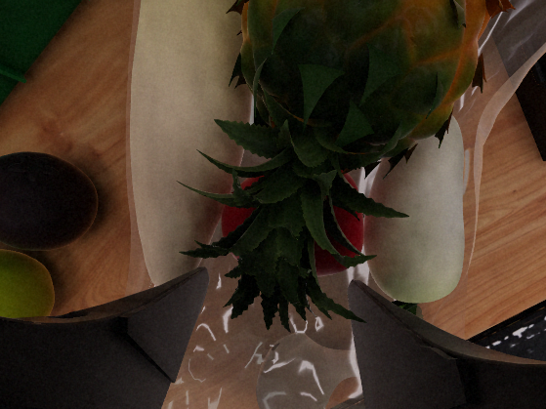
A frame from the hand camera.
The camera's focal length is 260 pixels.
To reach the surface at column 501, row 298, the hand has to go right.
The lateral move that lines the hand up with the food at pixel column 346, row 85 is 2.3 cm right.
The left/right displacement of the dark round fruit at pixel column 16, row 197 relative to the tool tip is 13.9 cm left.
Among the surface at column 538, row 244 and the surface at column 110, row 284, the end effector's fingertips are closer to the surface at column 110, row 284.
